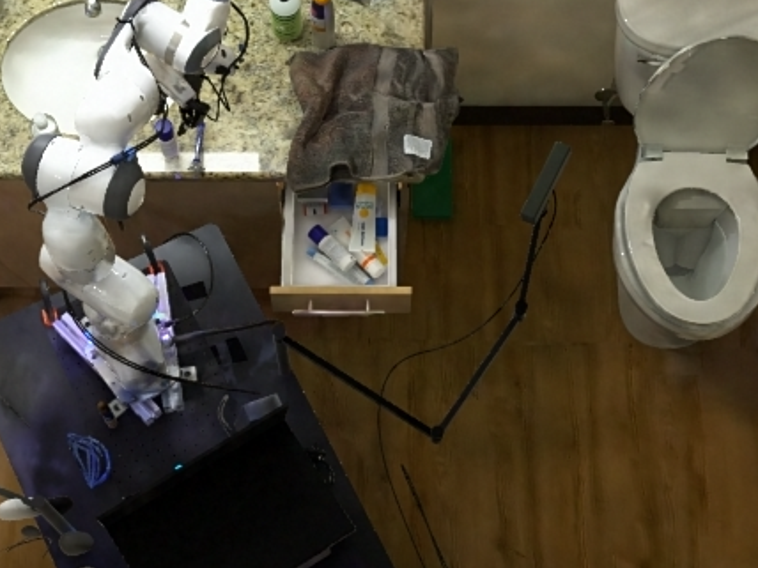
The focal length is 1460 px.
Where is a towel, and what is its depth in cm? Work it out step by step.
Position in the image: (379, 87)
Edge pixels: (301, 121), (460, 104)
Apparent size = sqrt((460 - 301)^2 + (121 - 104)^2) = 160 px
Physical size ≈ 35.2 cm
Depth = focal length * physical size / apparent size = 1460 * 35.2 / 160 = 321.2 cm
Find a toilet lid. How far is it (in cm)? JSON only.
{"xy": [705, 96], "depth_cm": 343.5}
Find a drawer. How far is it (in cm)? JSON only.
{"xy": [300, 271], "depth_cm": 323.4}
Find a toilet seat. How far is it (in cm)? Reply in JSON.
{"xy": [638, 222], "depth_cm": 356.5}
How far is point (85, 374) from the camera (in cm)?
314.8
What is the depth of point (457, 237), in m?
4.02
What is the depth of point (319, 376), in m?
3.90
